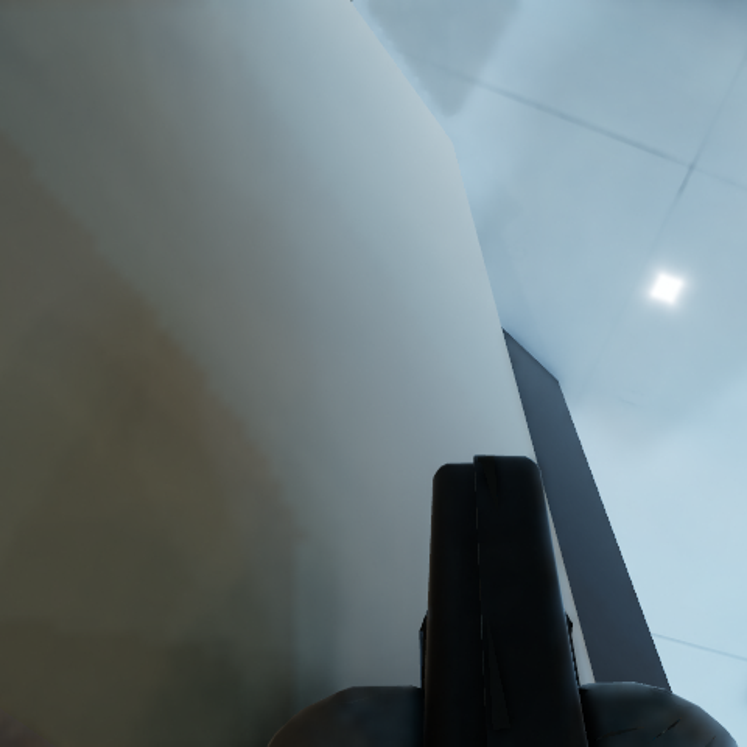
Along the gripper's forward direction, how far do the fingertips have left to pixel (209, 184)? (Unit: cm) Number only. 6.2
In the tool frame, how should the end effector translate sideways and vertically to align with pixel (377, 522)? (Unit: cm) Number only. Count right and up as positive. [-1.4, -1.4]
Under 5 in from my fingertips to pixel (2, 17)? Yes
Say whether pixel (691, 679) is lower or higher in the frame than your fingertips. Lower
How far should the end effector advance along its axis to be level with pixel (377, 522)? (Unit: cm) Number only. 1.8
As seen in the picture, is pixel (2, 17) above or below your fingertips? Above
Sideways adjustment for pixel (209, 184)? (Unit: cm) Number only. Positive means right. -4.4
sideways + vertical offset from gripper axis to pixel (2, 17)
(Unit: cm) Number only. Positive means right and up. [-6.2, 4.9]
